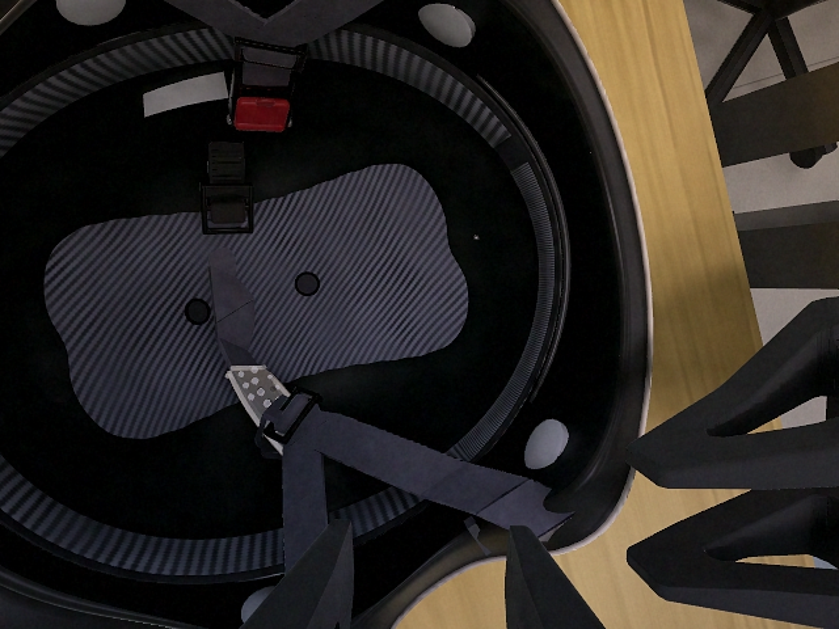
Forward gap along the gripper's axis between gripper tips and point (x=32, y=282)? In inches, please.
Around 5.4 inches forward.

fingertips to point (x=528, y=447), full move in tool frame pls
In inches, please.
Move 1.2 inches to the right, 2.0 inches down and 3.7 inches forward.

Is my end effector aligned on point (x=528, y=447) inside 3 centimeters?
nope

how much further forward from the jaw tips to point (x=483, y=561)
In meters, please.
About 0.082 meters, forward only.

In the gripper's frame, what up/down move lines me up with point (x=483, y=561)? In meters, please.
Move the gripper 0.087 meters down.

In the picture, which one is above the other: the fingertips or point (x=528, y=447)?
In the picture, point (x=528, y=447) is above the fingertips.

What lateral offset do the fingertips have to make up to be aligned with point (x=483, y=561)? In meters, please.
Something like 0.017 meters to the right.

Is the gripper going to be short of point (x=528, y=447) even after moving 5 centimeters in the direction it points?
yep

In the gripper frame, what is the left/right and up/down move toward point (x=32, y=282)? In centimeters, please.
To center point (x=32, y=282) on the tool axis, the gripper moves 15.0 centimeters to the left and 1.2 centimeters down.

